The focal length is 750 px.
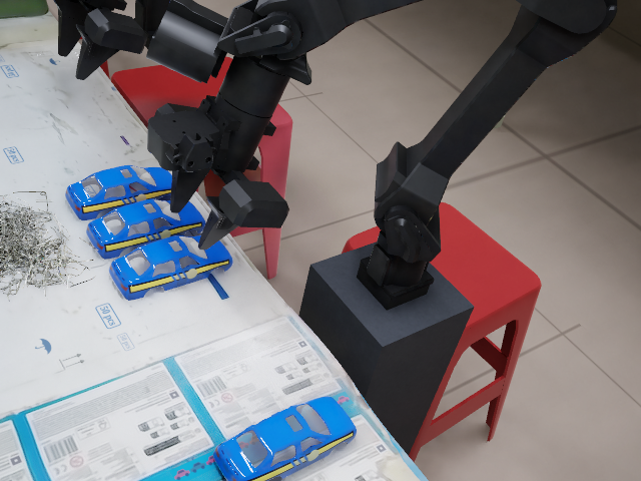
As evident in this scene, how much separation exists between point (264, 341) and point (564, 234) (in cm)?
167.4

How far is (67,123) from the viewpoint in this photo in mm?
1002

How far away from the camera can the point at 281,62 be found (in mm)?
697

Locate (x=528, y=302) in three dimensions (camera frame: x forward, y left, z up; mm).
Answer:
(1343, -371, -110)

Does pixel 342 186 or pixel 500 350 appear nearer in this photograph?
pixel 500 350

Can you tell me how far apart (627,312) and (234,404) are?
5.269 ft

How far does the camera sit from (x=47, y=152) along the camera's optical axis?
0.949 metres

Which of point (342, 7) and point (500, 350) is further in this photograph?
point (500, 350)

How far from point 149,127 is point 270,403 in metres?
0.285

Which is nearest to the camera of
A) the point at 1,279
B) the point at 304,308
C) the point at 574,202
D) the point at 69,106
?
the point at 1,279

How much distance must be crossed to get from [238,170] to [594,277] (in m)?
1.628

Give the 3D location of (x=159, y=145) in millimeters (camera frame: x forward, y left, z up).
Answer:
(694, 148, 87)

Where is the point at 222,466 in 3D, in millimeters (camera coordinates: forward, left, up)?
(646, 84, -194)

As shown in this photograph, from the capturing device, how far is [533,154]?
2.567m

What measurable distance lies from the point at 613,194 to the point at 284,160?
1312 millimetres

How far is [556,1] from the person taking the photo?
1.996ft

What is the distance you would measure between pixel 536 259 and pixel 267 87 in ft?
5.230

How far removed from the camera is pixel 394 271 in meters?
0.826

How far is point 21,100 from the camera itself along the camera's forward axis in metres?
1.021

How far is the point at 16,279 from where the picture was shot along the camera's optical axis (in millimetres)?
781

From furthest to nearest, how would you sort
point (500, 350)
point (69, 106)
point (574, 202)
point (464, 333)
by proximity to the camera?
point (574, 202), point (500, 350), point (464, 333), point (69, 106)

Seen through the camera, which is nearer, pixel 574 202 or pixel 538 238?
pixel 538 238

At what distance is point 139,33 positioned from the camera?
2.804 ft
